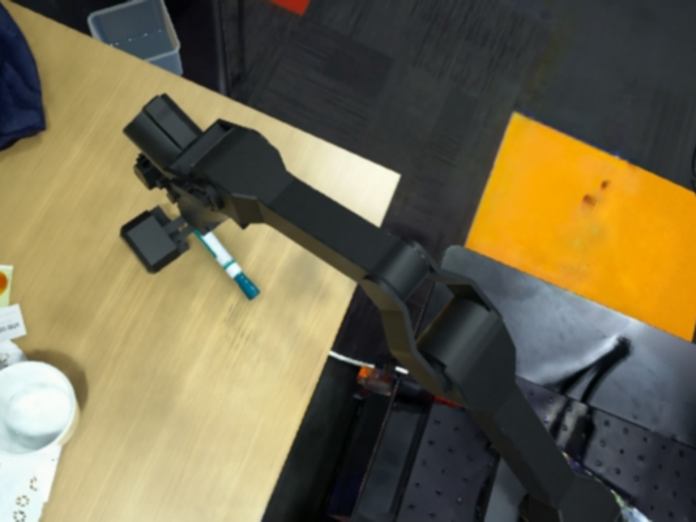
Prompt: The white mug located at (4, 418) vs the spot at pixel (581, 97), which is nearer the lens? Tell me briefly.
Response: the white mug located at (4, 418)

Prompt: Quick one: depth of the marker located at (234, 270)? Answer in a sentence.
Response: The marker located at (234, 270) sits about 87.9 cm away.

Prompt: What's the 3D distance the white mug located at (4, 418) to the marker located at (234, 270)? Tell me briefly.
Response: Roughly 30.1 cm in a straight line.

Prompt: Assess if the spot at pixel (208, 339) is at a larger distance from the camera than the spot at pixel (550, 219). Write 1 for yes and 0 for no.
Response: 0

